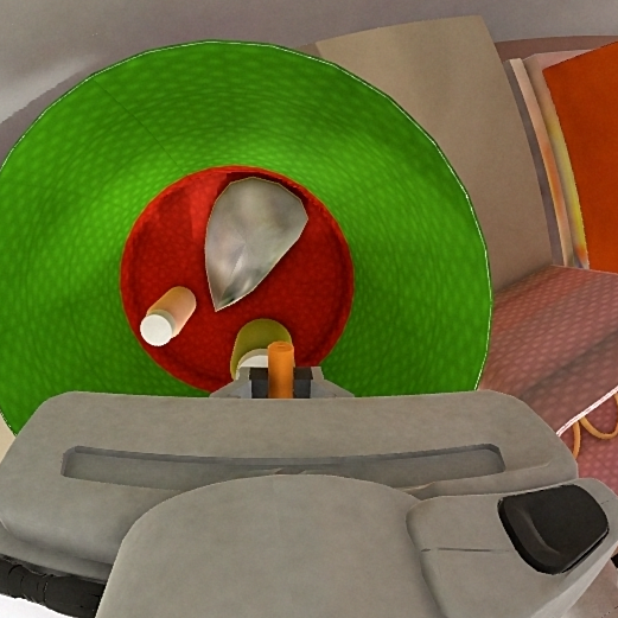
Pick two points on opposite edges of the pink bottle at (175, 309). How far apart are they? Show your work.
Actual size ~ 3.2 cm
Opposite edges: (161, 296), (187, 320)
Apparent size = sqrt((187 - 161)**2 + (320 - 296)**2) = 35 px
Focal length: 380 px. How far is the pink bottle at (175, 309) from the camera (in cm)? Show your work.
Distance from the camera = focal length * actual size / apparent size = 380 * 3.2 / 35 = 34.7 cm
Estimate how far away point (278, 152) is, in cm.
29.6
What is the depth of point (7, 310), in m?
0.24
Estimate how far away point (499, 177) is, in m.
0.36
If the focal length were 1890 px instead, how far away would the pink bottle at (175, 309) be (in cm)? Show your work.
Distance from the camera = focal length * actual size / apparent size = 1890 * 3.2 / 35 = 172.8 cm
